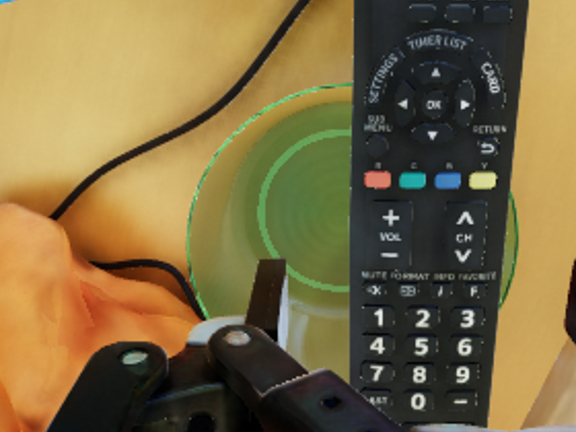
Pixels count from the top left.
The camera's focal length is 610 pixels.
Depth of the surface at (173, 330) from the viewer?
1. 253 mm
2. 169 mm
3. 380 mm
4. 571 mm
1
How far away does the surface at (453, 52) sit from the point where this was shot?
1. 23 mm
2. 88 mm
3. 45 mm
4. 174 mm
4
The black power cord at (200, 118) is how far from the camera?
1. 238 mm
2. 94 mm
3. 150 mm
1
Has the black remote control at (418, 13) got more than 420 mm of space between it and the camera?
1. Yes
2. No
2
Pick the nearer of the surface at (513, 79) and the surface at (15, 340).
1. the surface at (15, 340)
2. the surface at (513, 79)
2
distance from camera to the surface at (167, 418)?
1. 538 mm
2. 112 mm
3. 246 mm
2
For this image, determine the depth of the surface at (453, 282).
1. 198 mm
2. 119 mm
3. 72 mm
1
